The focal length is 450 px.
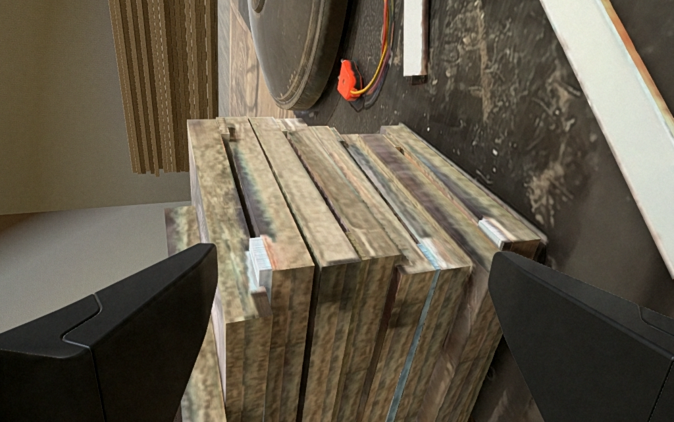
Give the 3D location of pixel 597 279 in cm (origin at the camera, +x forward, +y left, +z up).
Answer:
(23.9, -13.7, -3.6)

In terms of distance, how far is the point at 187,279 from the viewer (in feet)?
0.283

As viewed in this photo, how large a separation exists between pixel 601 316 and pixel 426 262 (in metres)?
0.176

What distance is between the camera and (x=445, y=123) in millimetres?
355

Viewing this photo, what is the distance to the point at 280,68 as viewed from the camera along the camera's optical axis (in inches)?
23.92

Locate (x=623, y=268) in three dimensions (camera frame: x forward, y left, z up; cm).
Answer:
(22.4, -14.2, -2.8)

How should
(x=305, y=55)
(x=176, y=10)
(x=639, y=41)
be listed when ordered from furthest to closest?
(x=176, y=10) > (x=305, y=55) > (x=639, y=41)

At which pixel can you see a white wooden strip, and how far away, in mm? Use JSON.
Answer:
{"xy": [418, 53], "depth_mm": 370}

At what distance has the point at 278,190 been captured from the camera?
10.68 inches

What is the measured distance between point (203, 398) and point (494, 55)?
271 mm

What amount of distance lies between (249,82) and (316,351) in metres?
1.104

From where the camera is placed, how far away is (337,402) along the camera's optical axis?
0.988ft

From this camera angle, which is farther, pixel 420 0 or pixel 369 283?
pixel 420 0

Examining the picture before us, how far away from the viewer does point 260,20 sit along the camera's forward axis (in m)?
0.636

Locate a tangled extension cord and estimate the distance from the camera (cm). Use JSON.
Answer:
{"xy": [348, 86], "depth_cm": 49.1}

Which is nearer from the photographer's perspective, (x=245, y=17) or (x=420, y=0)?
(x=420, y=0)

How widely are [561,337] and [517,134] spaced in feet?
0.736

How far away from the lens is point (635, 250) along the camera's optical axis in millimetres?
218

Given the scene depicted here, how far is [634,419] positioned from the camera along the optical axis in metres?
0.068
